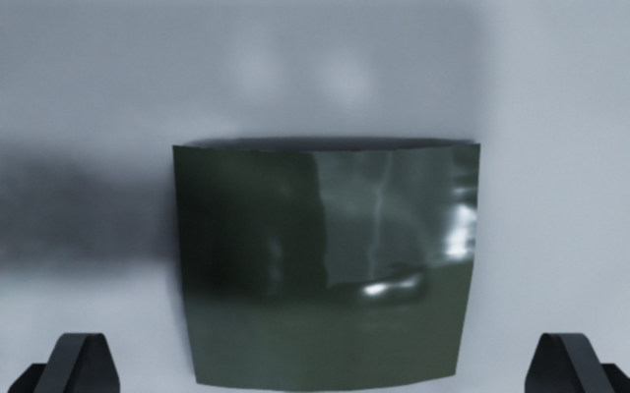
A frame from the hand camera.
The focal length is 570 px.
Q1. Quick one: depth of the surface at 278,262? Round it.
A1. Estimated at 0.13 meters.

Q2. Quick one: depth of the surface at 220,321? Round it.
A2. Estimated at 0.14 meters.

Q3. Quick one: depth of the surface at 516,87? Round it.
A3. Estimated at 0.13 meters.

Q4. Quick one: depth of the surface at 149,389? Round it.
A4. Estimated at 0.16 meters.

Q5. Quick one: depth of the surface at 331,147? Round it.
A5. Estimated at 0.13 meters.

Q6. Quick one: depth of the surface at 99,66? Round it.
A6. Estimated at 0.13 meters.

